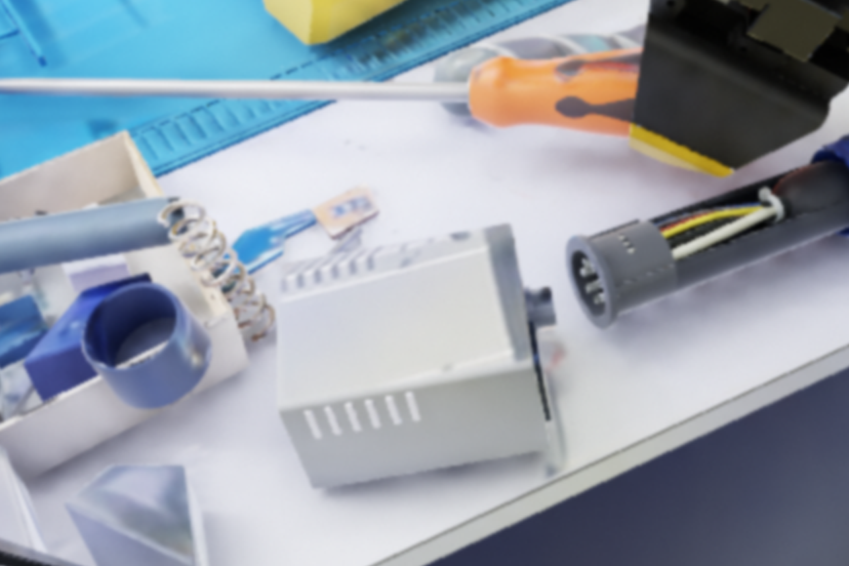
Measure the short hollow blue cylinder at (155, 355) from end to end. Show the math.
Real span ≈ 3.7 cm
Endpoints: (104, 298), (188, 392)
Span in the image = √((188 − 104)² + (392 − 298)²) = 126 px
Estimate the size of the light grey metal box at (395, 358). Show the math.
Real span ≈ 7.2 cm
Endpoints: (277, 379), (537, 334)
Span in the image = √((537 − 277)² + (379 − 334)²) = 264 px
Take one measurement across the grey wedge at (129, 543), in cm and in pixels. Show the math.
Real span ≈ 3.1 cm
Endpoints: (88, 550), (204, 532)
Span in the image = √((204 − 88)² + (550 − 532)²) = 117 px
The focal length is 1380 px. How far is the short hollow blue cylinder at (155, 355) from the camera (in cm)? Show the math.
Depth = focal length × real span / span in the image = 1380 × 3.7 / 126 = 40.5 cm
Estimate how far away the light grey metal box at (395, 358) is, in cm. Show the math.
Depth = focal length × real span / span in the image = 1380 × 7.2 / 264 = 37.6 cm
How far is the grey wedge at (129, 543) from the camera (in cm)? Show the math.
Depth = focal length × real span / span in the image = 1380 × 3.1 / 117 = 36.6 cm
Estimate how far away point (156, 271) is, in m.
0.457
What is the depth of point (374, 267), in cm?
39.5
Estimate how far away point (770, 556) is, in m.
0.542
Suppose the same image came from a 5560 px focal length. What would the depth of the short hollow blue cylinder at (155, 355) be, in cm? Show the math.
Depth = focal length × real span / span in the image = 5560 × 3.7 / 126 = 163.3 cm
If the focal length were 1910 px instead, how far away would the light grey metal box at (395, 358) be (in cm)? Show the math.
Depth = focal length × real span / span in the image = 1910 × 7.2 / 264 = 52.1 cm
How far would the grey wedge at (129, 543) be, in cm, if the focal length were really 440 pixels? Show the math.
Depth = focal length × real span / span in the image = 440 × 3.1 / 117 = 11.7 cm
